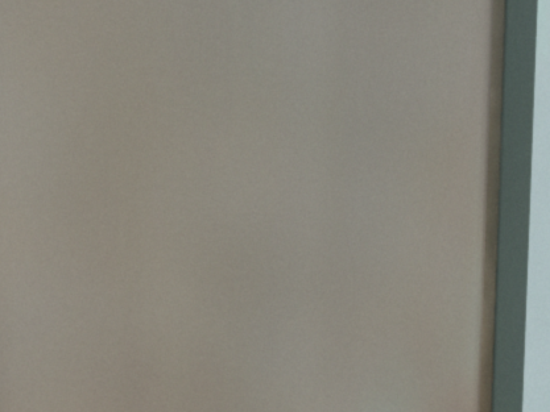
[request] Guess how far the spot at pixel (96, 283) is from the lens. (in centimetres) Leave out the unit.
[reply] 93.0
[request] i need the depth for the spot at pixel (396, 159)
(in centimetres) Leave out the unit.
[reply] 99.2
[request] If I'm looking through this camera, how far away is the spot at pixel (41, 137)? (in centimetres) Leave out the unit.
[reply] 90.6
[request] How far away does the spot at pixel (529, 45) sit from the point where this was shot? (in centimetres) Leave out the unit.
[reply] 100.3
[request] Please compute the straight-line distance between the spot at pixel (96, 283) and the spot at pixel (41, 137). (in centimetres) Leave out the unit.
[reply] 11.3
